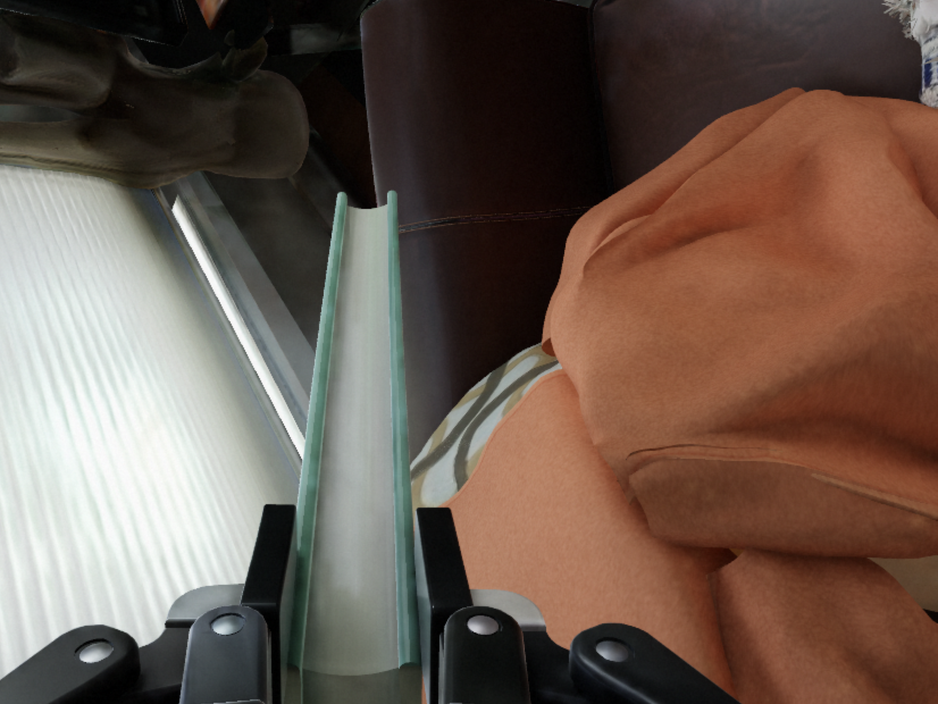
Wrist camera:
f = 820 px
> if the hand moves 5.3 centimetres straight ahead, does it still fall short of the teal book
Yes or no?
No
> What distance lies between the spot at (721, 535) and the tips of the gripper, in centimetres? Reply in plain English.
Straight-line range from the fingertips to the spot at (721, 535): 25.3 centimetres.
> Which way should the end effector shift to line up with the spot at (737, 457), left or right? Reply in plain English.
The spot at (737, 457) lies to the gripper's right.
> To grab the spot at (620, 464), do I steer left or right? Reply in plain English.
The side of the gripper that the spot at (620, 464) is on is the right.
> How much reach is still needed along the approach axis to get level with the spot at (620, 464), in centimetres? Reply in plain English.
The axial distance from the jaws to the spot at (620, 464) is 20.2 centimetres.
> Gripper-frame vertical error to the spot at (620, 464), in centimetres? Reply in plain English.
For the arm to point straight at the spot at (620, 464), its up/down shift in gripper coordinates is 7.2 centimetres down.
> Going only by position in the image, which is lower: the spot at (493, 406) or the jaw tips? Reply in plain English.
In the image, the jaw tips appear lower than the spot at (493, 406).
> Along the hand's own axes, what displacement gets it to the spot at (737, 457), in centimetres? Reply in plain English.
In the gripper's frame, the offset from the fingertips to the spot at (737, 457) is 17.0 centimetres to the right, 6.0 centimetres down and 18.3 centimetres forward.
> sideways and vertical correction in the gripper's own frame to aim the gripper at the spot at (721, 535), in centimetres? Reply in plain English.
The in-plane displacement from the gripper axis to the spot at (721, 535) amounts to 16.0 centimetres to the right and 9.2 centimetres down.
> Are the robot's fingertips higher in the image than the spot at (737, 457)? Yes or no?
No.
